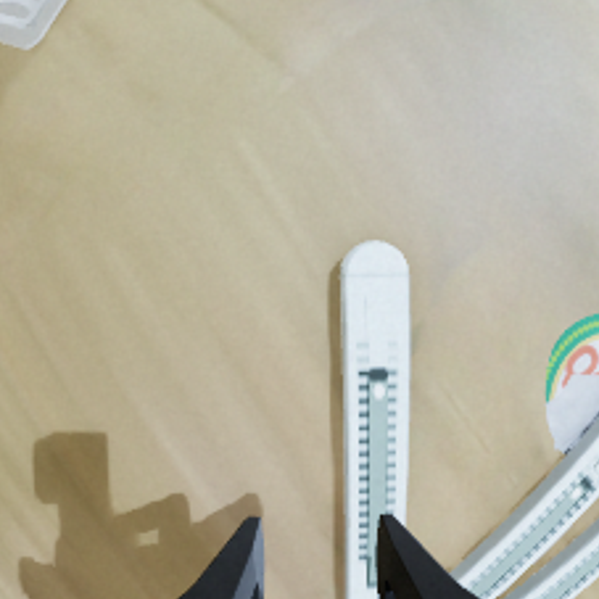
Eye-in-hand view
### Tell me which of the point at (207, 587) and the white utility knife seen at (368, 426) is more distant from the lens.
the white utility knife seen at (368, 426)

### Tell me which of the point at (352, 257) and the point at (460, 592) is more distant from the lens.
the point at (352, 257)

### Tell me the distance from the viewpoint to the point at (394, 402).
161 millimetres

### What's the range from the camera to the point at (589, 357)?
170 millimetres

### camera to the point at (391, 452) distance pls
162 millimetres

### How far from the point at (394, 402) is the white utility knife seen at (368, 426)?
12 millimetres

